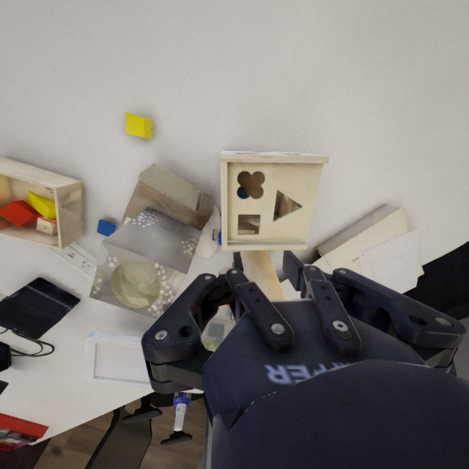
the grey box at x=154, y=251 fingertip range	6.0 in.
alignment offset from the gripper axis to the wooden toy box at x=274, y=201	Right 1.4 in, up 1.7 in.
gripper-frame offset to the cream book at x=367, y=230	Right 11.0 in, down 1.2 in, forward 8.0 in.
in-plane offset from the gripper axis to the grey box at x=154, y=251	Left 5.3 in, down 0.8 in.
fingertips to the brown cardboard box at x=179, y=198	8.5 in.
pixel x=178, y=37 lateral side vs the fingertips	Left.
